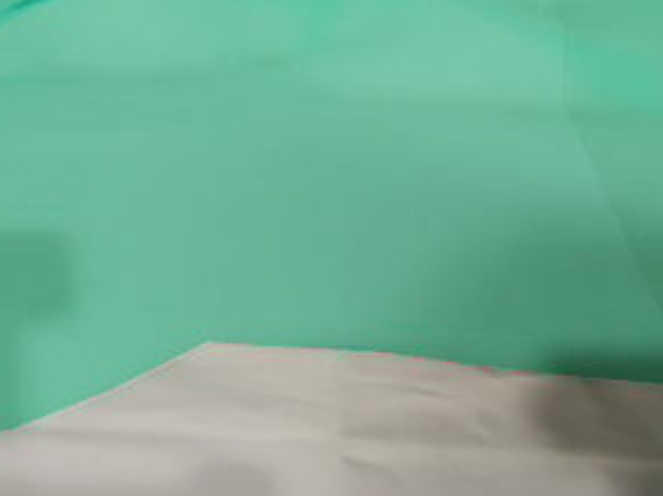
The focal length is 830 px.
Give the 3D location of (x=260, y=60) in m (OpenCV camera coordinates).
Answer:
(-0.035, -0.088, 0.409)

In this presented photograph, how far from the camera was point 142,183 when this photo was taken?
324mm

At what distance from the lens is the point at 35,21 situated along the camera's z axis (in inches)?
15.29

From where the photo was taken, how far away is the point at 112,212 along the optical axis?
307 millimetres

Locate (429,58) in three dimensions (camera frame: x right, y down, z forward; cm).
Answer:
(4.1, -8.4, 40.2)

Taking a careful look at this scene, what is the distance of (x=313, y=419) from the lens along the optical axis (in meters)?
0.237

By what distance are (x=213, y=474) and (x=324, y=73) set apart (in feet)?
0.747

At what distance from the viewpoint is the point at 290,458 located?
226 mm

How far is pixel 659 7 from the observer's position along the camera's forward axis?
1.376 ft

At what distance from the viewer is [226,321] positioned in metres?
0.269

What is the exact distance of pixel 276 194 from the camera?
1.072 ft

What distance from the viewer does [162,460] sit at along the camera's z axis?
0.725 ft

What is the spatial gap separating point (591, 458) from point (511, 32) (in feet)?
0.740

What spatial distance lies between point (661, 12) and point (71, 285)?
11.60 inches

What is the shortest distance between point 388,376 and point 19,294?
0.124 m

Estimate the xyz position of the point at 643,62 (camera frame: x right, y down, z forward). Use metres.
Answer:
(0.132, -0.078, 0.406)

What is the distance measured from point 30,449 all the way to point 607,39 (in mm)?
313
